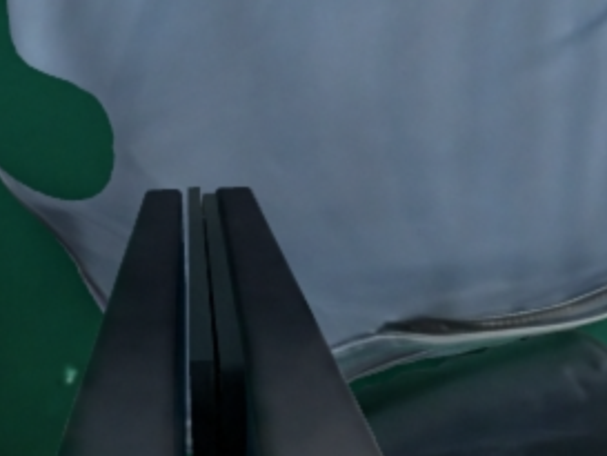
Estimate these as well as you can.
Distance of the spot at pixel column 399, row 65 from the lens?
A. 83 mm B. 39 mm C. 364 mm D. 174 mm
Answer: D.
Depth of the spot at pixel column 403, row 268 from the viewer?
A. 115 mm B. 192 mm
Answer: B.
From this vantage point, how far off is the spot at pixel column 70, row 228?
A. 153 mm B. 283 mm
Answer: A.
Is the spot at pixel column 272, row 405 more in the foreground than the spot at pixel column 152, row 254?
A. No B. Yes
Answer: B.
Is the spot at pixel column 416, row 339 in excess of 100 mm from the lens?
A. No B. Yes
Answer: B.
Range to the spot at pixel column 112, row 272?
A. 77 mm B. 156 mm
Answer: B.
